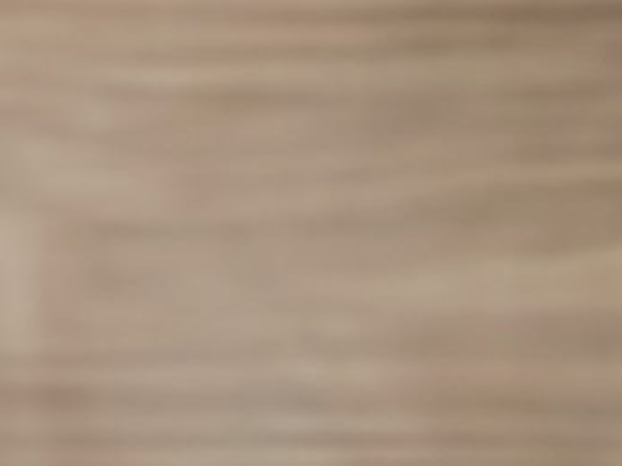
The photo places pixel (x=621, y=27) at a depth of 27.4 cm.
Pixel (x=358, y=132) appears at a camera distance of 27.9 cm.
The real-world distance between pixel (x=621, y=27) and pixel (x=335, y=389) is approximately 10.2 cm.
The camera depth at pixel (x=514, y=159) is 28.2 cm.
The camera depth at pixel (x=481, y=11) is 27.2 cm.
